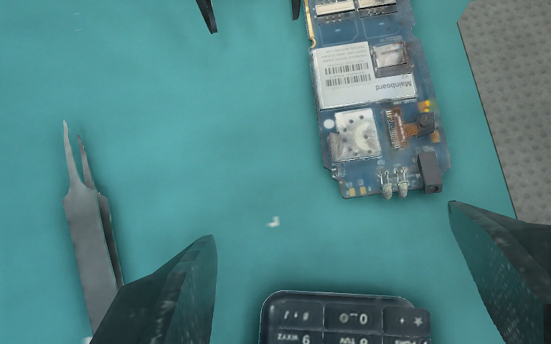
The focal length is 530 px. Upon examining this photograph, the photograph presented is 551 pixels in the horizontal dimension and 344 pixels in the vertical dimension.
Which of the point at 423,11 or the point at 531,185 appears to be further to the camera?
the point at 423,11

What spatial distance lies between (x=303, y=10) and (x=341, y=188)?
90 millimetres

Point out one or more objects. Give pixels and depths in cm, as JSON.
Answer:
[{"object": "blue circuit board", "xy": [379, 74], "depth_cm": 22.3}, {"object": "silver tweezers", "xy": [103, 283], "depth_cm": 19.4}]

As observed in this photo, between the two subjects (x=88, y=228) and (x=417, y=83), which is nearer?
(x=88, y=228)

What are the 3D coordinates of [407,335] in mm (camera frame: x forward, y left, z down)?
(171, -42, 53)

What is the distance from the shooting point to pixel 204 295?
0.387 feet

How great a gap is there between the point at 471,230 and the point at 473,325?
8.6cm

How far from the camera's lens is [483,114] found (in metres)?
0.215

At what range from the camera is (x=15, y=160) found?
23.1cm

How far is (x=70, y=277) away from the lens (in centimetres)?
20.8

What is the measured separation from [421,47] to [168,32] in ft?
0.377

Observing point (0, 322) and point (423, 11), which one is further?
point (423, 11)

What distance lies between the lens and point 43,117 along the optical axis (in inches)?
9.36

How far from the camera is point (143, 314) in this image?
0.310 feet

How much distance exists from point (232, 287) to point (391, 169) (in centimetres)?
7.6

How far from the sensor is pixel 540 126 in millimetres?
209

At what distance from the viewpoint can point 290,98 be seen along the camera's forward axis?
228 mm

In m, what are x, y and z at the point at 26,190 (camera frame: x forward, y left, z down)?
(0.224, 0.105, 0.008)
